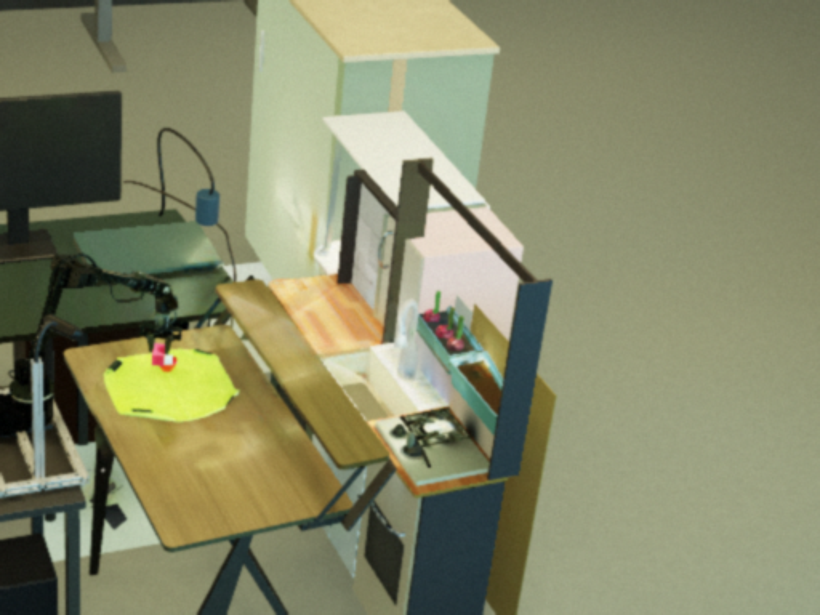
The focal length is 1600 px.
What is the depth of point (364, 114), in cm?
485.5
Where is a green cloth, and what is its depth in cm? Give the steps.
Location: (200, 388)
Opposite edges: (105, 385), (232, 385)
Apparent size = 232 - 105 = 127 px
Physical size ~ 29.8 cm
Depth = focal length * physical size / apparent size = 1600 * 29.8 / 127 = 375.4 cm
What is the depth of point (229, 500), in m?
3.456
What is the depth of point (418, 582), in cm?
396.4
